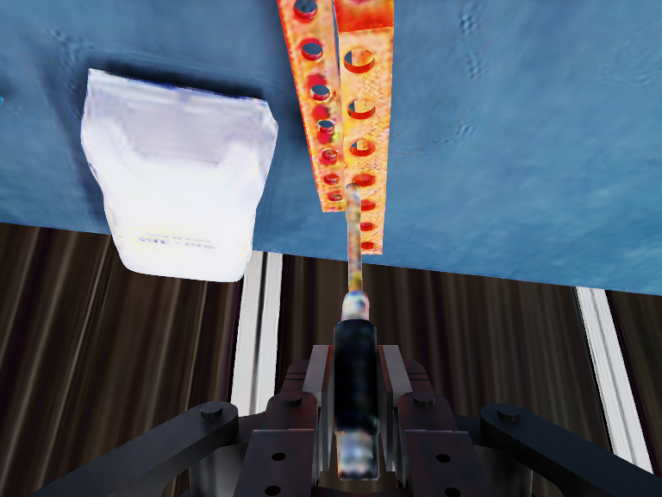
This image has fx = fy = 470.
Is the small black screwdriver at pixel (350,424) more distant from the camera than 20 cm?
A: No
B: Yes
A
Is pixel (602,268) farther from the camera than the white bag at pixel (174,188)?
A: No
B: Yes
B
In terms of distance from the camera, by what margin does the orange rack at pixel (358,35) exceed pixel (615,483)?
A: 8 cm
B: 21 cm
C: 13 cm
A
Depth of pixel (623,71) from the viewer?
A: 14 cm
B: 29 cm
B
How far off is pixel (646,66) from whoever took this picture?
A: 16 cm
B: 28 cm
B
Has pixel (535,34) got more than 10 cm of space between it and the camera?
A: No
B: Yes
B
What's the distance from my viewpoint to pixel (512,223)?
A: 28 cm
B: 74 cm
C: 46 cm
C
